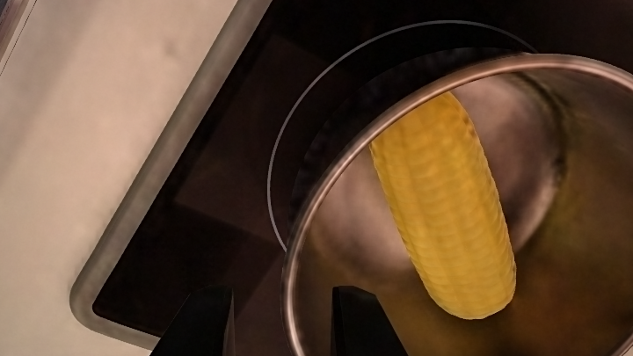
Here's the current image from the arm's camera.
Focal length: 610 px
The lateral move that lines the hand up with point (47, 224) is 75 mm to the left.
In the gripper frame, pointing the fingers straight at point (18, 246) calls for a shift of 86 mm to the left and 14 mm down.
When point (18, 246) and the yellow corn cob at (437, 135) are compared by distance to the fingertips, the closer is the yellow corn cob at (437, 135).
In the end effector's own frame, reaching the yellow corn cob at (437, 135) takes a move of 41 mm to the right, 31 mm up and 38 mm forward.
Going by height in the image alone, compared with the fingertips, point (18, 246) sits higher.
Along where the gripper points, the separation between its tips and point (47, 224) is 54 mm.
